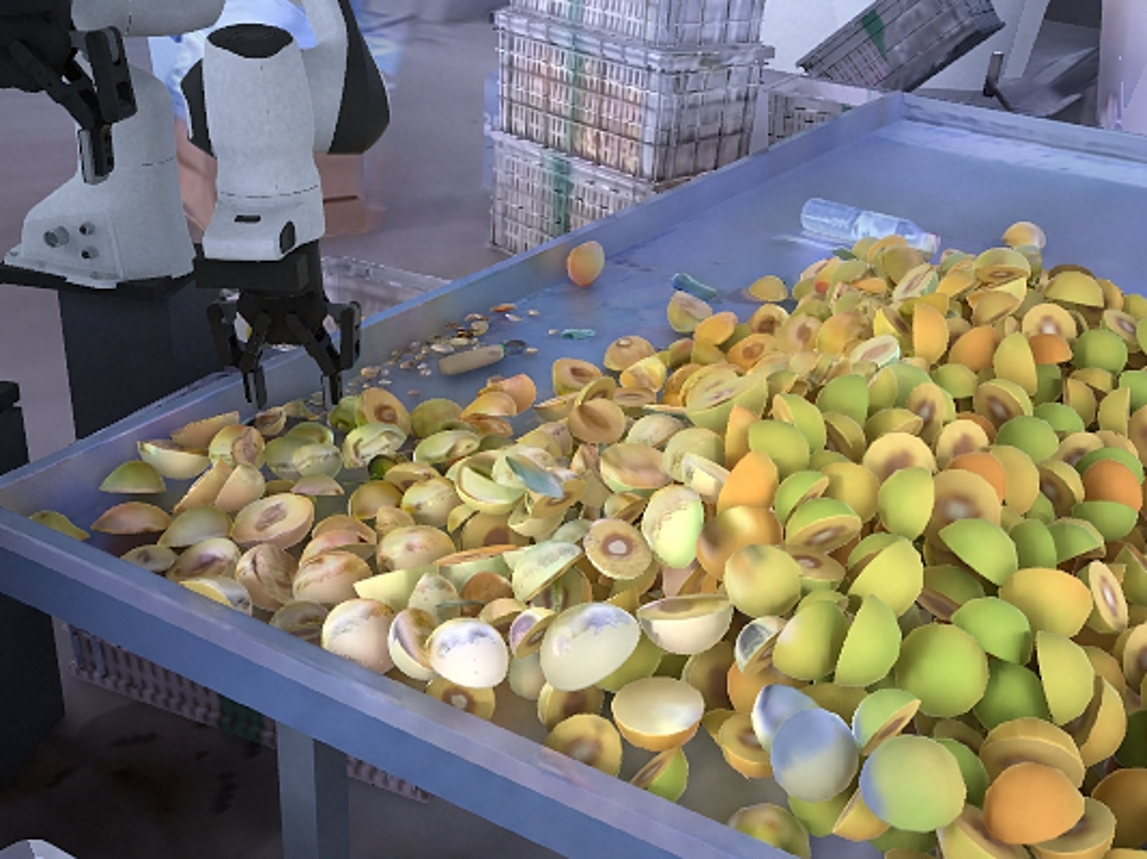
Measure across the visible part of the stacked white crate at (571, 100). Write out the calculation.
True size ≈ 56.2 cm
Edge pixels: (499, 86), (752, 118)
Apparent size = √((752 − 499)² + (118 − 86)²) = 255 px
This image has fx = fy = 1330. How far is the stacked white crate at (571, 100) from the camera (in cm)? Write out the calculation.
Depth = focal length × true size / apparent size = 1330 × 56.2 / 255 = 293.1 cm
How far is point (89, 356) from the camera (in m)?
1.652
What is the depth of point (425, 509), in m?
1.118
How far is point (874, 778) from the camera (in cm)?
75.5
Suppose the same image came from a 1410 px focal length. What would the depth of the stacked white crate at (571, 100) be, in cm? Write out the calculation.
Depth = focal length × true size / apparent size = 1410 × 56.2 / 255 = 310.8 cm
